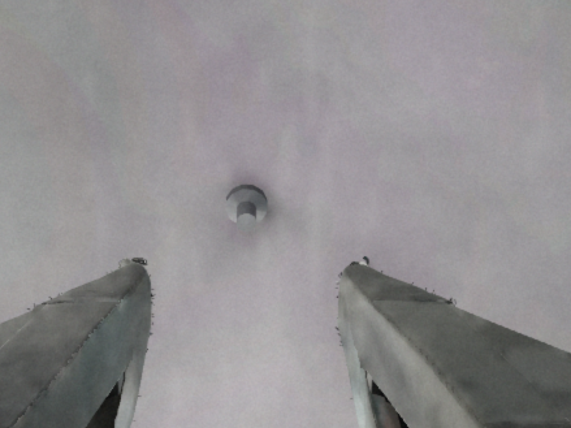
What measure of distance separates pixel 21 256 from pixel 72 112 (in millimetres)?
35

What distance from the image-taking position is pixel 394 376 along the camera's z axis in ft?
0.403

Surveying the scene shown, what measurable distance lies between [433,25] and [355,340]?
0.208ft

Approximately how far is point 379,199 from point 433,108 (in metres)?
0.022

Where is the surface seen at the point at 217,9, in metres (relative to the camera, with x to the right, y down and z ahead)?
(-0.012, -0.037, 0.174)

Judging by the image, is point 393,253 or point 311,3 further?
point 393,253

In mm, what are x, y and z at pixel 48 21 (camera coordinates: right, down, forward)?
(-43, -35, 174)

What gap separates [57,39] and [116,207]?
0.118 feet

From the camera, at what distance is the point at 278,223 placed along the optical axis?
196 mm

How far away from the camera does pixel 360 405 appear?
0.146 m

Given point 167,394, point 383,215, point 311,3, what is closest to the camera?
point 311,3

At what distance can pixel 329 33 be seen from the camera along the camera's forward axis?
177 millimetres

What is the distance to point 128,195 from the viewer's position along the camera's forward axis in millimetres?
192

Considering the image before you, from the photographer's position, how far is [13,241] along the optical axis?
0.644ft

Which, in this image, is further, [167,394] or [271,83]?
[167,394]

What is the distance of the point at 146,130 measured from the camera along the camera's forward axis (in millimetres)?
185

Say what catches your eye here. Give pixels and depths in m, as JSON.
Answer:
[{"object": "flanged peg", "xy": [241, 212], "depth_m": 0.187}]

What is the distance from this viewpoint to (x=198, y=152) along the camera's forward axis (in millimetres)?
188
